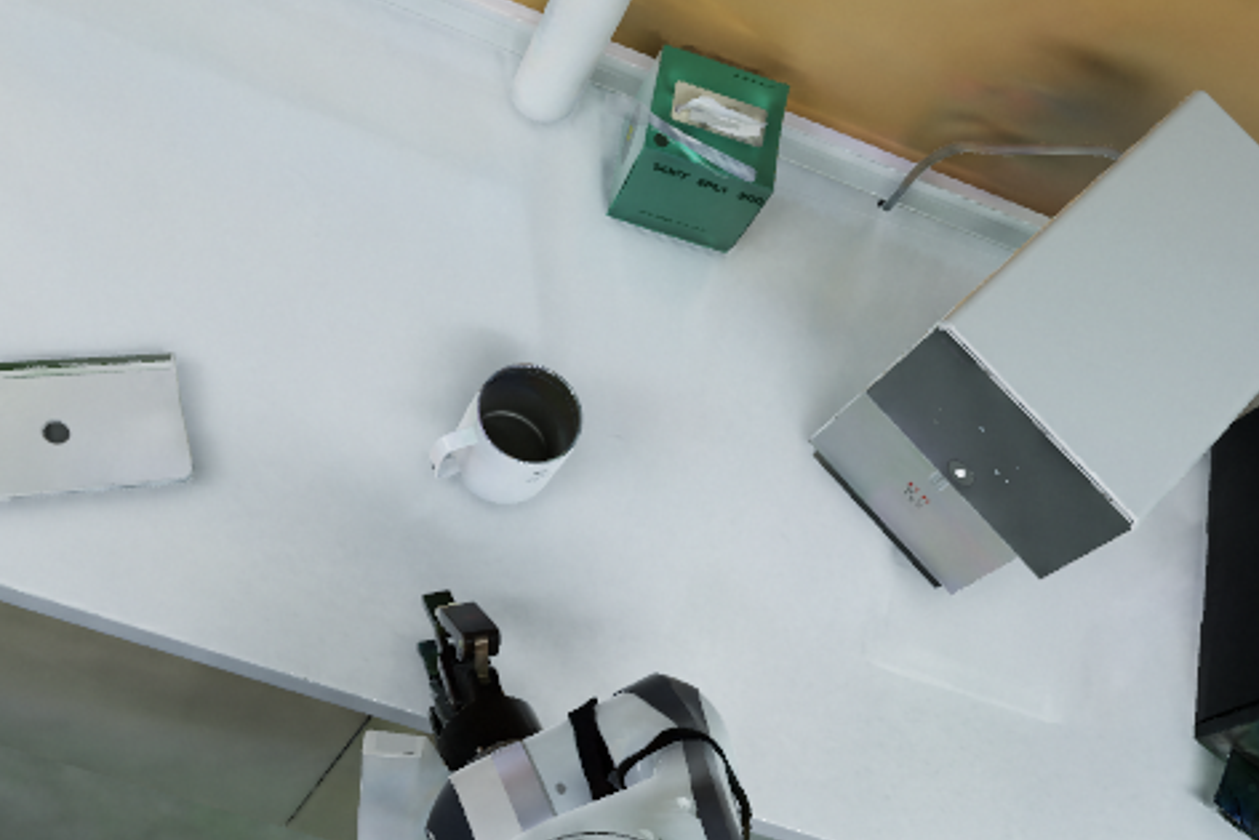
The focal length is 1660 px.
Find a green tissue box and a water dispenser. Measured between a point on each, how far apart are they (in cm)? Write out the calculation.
Green tissue box: pixel (678, 158), depth ≈ 136.0 cm
Water dispenser: pixel (1121, 332), depth ≈ 108.8 cm
Gap across the image ≈ 32.8 cm
Depth gap = 136.0 - 108.8 = 27.2 cm
Distance = √(gap across the image² + depth gap²) = √(32.8² + 27.2²) = 42.6 cm
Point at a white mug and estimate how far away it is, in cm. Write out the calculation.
Pixel: (524, 433)
Edge pixels: (469, 488), (562, 376)
Size in pixels = √((562 - 469)² + (488 - 376)²) = 146 px
Real size ≈ 11.7 cm
Distance from the camera = focal length · real size / size in pixels = 1660 · 11.7 / 146 = 133.0 cm
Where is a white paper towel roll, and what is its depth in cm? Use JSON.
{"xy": [556, 54], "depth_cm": 137.7}
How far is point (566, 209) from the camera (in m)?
1.440
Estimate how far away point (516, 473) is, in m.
1.247
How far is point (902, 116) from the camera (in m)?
1.487
